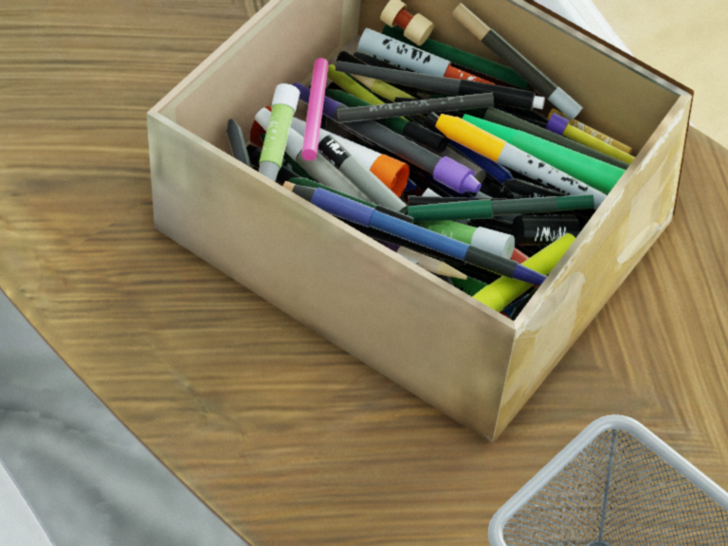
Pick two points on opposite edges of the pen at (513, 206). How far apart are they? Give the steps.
True size: about 10.4 cm
Edges: (407, 212), (594, 203)
Size in pixels = sqrt((594 - 407)^2 + (212 - 203)^2) = 187 px
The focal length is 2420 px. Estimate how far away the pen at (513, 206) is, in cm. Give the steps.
Depth = focal length * true size / size in pixels = 2420 * 10.4 / 187 = 134.6 cm
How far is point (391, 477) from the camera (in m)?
1.313
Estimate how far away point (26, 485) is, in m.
1.866
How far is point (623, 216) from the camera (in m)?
1.326
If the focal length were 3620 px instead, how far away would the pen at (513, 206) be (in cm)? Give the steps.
Depth = focal length * true size / size in pixels = 3620 * 10.4 / 187 = 201.3 cm
